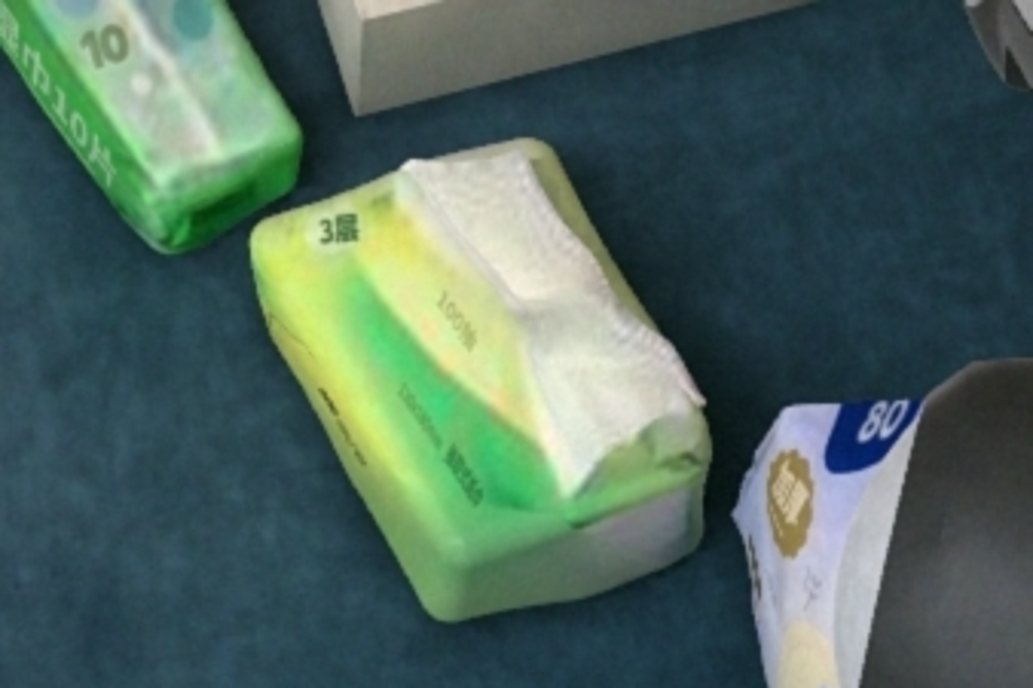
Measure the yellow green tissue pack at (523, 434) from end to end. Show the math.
True span: about 14.7 cm
Edge pixels: (382, 177), (609, 590)
Span in pixels = sqrt((609 - 382)^2 + (590 - 177)^2) = 471 px
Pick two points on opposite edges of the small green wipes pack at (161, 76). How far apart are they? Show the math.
True span: about 6.7 cm
Edge pixels: (67, 140), (237, 25)
Span in pixels = sqrt((237 - 67)^2 + (140 - 25)^2) = 205 px
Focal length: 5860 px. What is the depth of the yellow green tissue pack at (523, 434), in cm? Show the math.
Depth = focal length * true span / span in pixels = 5860 * 14.7 / 471 = 182.9 cm
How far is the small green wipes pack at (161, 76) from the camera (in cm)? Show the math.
Depth = focal length * true span / span in pixels = 5860 * 6.7 / 205 = 191.5 cm
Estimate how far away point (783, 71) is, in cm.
192.2
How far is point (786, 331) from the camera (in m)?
1.884
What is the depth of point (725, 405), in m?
1.873
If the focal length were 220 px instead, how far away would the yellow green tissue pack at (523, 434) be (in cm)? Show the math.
Depth = focal length * true span / span in pixels = 220 * 14.7 / 471 = 6.9 cm
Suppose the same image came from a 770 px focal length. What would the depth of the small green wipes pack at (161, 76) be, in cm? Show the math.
Depth = focal length * true span / span in pixels = 770 * 6.7 / 205 = 25.2 cm
